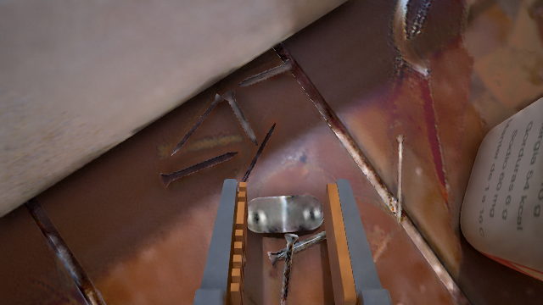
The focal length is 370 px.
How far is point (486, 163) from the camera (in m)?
0.15
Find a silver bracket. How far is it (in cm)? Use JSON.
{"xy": [302, 214], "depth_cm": 15.8}
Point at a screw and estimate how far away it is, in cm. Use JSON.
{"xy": [309, 241], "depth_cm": 16.0}
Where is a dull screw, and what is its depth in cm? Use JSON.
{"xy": [236, 108], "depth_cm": 16.9}
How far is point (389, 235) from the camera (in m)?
0.16
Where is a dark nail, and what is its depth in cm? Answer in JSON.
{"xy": [245, 178], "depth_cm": 16.5}
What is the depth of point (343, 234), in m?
0.10
